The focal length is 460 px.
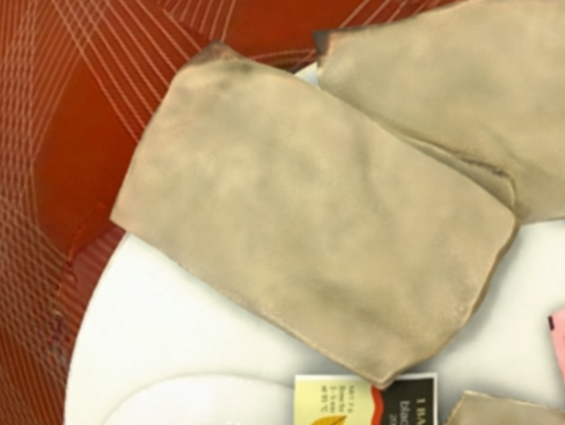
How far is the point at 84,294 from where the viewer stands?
0.529 meters

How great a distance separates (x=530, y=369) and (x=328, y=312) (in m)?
0.100

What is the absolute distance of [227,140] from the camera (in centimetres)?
20.8

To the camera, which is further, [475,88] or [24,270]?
[24,270]

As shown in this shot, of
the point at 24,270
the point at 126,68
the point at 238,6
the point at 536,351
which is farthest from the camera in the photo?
the point at 24,270

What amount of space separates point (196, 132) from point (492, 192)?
0.137 metres

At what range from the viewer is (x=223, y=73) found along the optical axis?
0.210 meters

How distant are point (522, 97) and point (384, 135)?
0.066m

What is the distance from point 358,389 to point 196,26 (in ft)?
1.445

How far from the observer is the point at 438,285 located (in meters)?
0.180

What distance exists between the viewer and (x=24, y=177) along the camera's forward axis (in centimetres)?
55.1

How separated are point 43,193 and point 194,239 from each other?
1.411 ft

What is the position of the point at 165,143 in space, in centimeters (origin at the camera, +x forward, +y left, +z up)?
(20.9, 5.5, 3.1)

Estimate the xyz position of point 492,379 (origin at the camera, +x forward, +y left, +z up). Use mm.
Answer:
(189, -95, -80)

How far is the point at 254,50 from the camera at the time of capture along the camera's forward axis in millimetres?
488

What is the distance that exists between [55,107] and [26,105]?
0.190 ft

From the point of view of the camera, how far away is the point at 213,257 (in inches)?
8.18

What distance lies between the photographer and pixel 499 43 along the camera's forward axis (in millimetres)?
179

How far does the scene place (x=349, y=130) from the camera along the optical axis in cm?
19.4

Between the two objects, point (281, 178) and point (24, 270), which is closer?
point (281, 178)

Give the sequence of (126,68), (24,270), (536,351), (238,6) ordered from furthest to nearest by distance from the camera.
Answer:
(24,270) → (126,68) → (238,6) → (536,351)

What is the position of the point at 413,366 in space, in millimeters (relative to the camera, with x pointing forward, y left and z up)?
(196, -58, -71)
